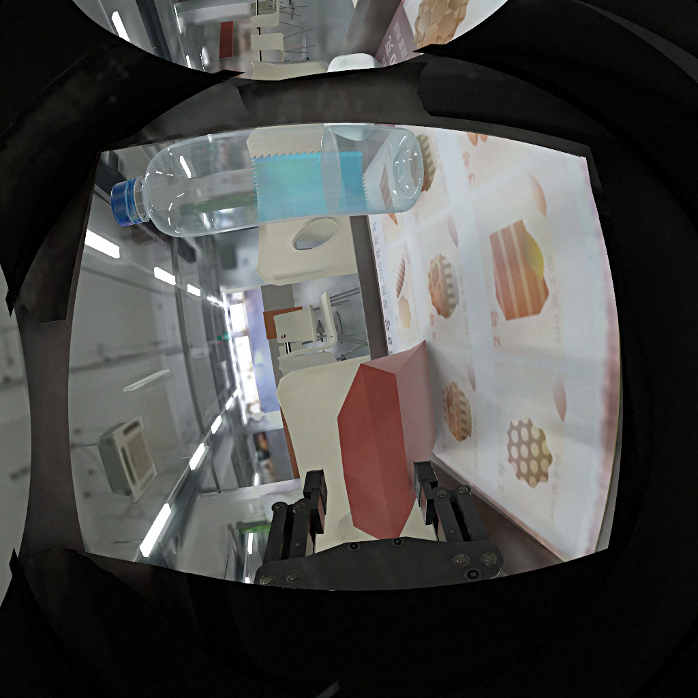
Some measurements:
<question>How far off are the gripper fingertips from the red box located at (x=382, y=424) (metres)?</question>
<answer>0.030 meters</answer>
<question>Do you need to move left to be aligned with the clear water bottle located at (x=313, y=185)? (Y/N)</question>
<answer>Y</answer>
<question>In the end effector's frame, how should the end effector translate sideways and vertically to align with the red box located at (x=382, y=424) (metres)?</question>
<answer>Right: 0.006 meters; up: 0.029 meters</answer>
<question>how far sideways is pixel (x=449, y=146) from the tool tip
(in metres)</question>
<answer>Right: 0.047 meters</answer>
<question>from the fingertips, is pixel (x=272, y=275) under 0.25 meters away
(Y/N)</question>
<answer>N</answer>
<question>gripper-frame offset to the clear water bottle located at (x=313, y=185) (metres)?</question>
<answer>Left: 0.031 meters; up: 0.150 meters; forward: 0.064 meters</answer>
